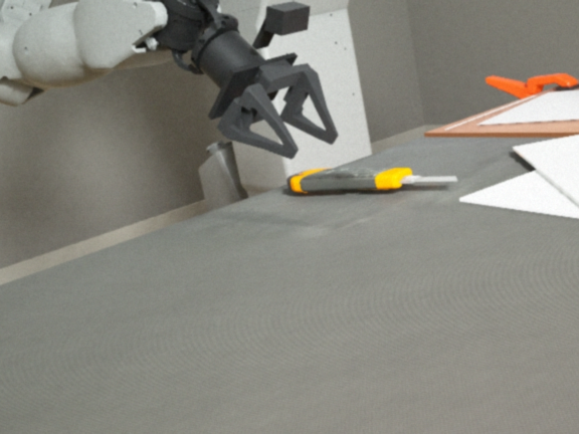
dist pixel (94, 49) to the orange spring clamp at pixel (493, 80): 24.3 in
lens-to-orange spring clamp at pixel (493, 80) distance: 49.2 in
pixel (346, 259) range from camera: 24.2 in
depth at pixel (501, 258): 21.7 in
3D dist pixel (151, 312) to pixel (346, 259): 5.9 in
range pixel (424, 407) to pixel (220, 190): 48.3 in
